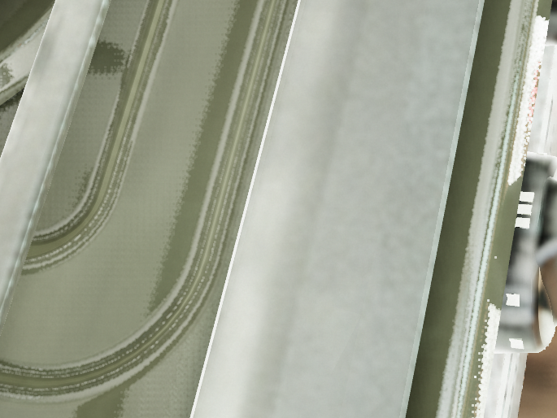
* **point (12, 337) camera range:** 0.25 metres
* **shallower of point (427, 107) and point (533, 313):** Point (427, 107)
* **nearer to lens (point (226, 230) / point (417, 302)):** Point (417, 302)
